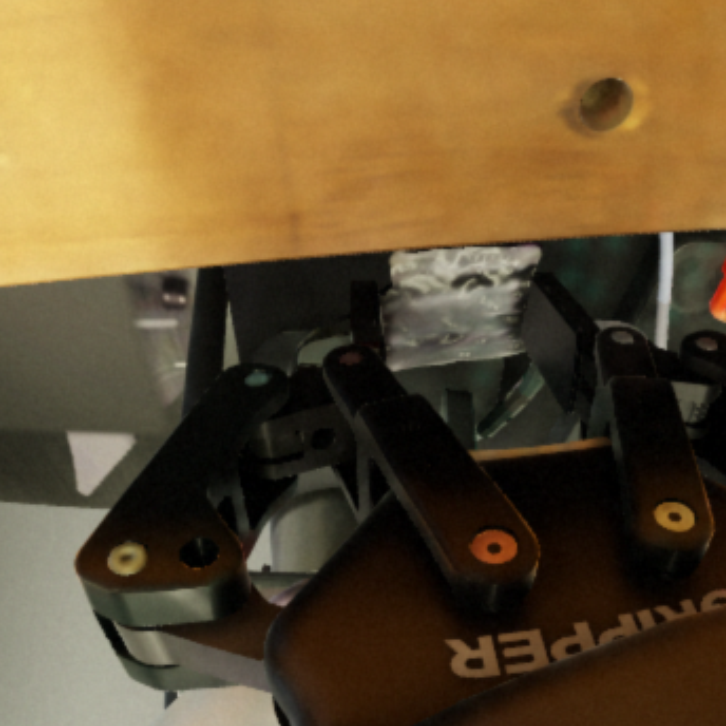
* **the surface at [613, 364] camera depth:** 4.6 in
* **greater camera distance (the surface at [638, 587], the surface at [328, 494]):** The surface at [328, 494]
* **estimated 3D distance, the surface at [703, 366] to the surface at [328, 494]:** 10.3 in
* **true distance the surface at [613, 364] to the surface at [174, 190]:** 3.4 in
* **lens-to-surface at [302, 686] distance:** 2.7 in
